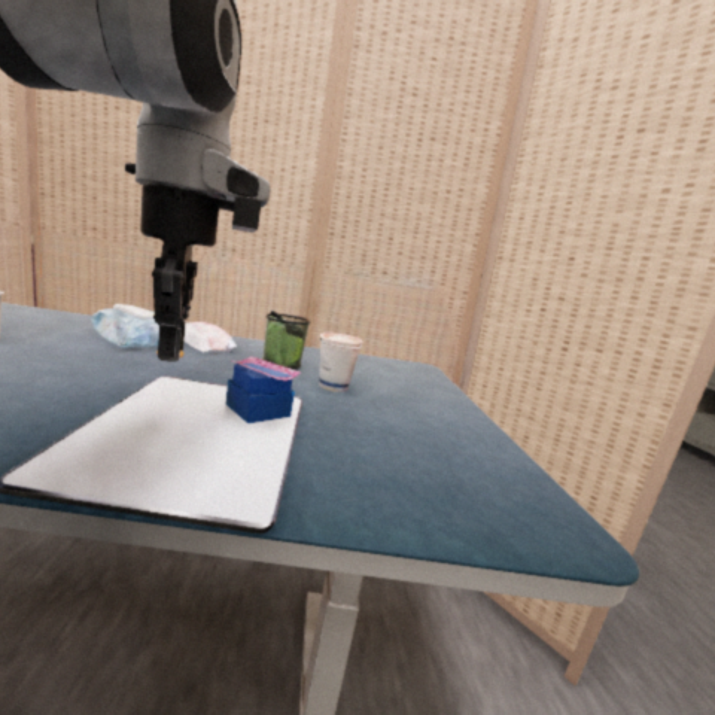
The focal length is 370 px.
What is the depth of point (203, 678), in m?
0.82
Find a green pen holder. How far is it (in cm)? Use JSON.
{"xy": [291, 331], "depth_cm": 71.4}
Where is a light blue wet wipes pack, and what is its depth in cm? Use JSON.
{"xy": [142, 323], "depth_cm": 73.5}
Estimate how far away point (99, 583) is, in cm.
101.2
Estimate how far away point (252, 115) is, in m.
1.09
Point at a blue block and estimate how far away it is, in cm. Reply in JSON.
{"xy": [274, 399], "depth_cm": 47.1}
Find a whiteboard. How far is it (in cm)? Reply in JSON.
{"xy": [194, 444], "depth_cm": 39.0}
